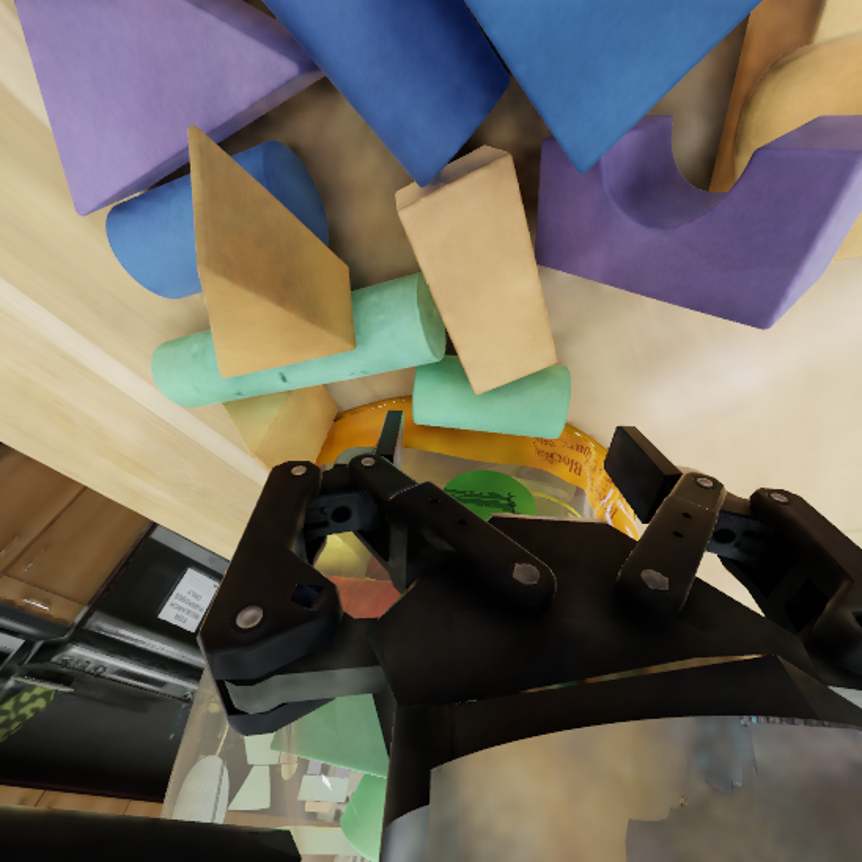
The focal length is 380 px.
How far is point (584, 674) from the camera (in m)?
0.064
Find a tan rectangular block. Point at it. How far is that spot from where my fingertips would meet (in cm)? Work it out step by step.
Where the fingertips would meet: pixel (504, 423), depth ≈ 17.0 cm
Tan rectangular block: pixel (478, 246), depth ≈ 12.8 cm
Forward = object depth − fingertip depth = 12.8 − 17.0 = -4.2 cm
Right of the fingertips ≈ -1.5 cm
Down from the fingertips ≈ -5.6 cm
Straight-line distance = √(forward² + right² + down²) = √((-4.2)² + (-1.5)² + (-5.6)²) = 7.2 cm
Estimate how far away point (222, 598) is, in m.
0.069
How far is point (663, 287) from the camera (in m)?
0.111
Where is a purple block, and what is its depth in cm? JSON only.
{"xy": [729, 252], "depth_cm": 9.5}
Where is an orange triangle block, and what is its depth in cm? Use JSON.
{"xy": [285, 293], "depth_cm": 12.0}
